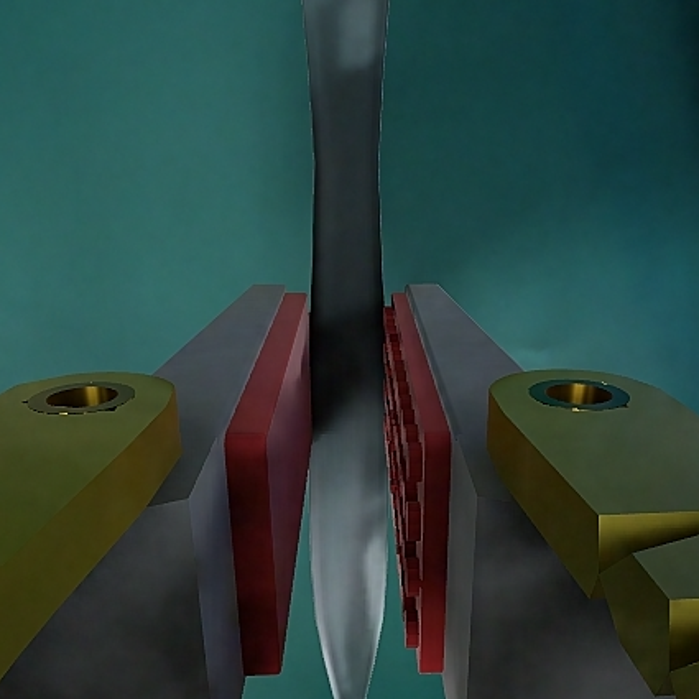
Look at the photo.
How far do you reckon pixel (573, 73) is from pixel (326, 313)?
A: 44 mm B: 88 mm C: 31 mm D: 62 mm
B
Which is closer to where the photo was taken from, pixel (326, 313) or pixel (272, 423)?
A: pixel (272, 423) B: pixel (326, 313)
A
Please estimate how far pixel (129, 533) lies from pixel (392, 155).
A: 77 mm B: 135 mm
B
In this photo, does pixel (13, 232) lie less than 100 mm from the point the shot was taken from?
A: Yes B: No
B
